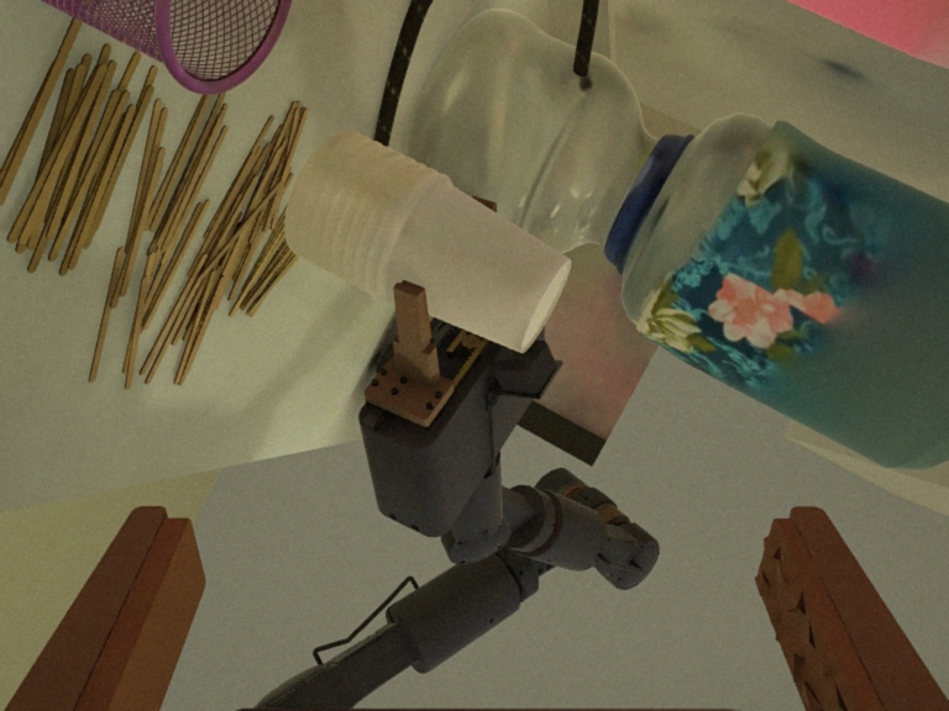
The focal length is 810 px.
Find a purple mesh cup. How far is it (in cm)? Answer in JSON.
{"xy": [271, 40], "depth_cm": 40.7}
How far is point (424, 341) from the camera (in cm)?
38.8
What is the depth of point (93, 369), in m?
0.566
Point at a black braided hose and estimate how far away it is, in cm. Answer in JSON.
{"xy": [412, 14], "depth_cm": 72.1}
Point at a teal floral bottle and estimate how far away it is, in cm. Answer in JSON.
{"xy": [824, 264], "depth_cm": 75.0}
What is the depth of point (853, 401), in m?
0.782
